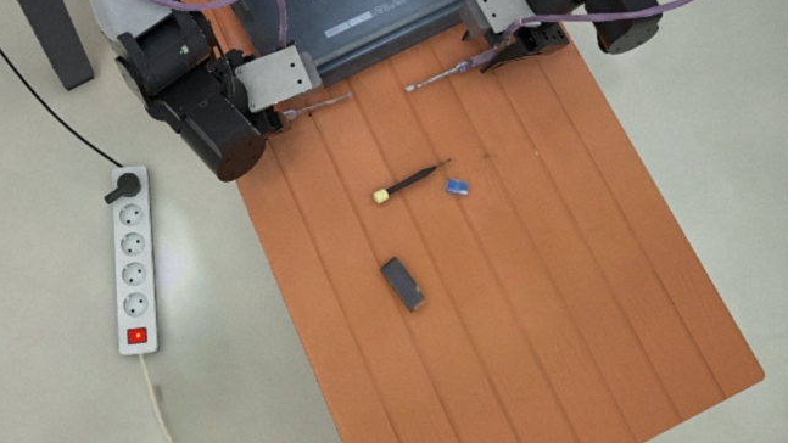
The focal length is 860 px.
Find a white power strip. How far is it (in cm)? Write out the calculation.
Position in the image: (138, 205)
Endpoints: (125, 166), (136, 355)
Size in the image = sqrt((136 - 125)^2 + (355 - 166)^2) = 189 px
Physical size: about 30.1 cm
Depth = focal length * physical size / size in the image = 860 * 30.1 / 189 = 137.0 cm
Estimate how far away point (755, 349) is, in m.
1.41
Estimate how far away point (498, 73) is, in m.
1.06
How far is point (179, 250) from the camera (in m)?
1.40
